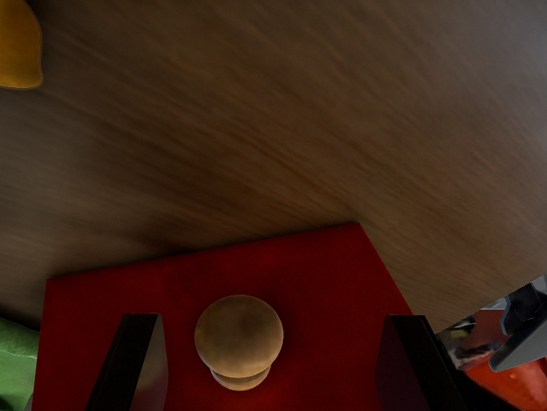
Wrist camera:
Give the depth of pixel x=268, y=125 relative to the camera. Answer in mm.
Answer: About 118 millimetres from the camera.
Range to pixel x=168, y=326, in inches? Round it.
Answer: 5 inches or so.
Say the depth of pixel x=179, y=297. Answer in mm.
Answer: Pixel x=179, y=297 sits about 137 millimetres away.
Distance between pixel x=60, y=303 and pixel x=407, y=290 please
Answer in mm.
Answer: approx 173 millimetres
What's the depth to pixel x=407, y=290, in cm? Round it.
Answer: The camera is 23 centimetres from pixel x=407, y=290.
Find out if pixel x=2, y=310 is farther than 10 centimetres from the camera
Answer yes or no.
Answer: yes
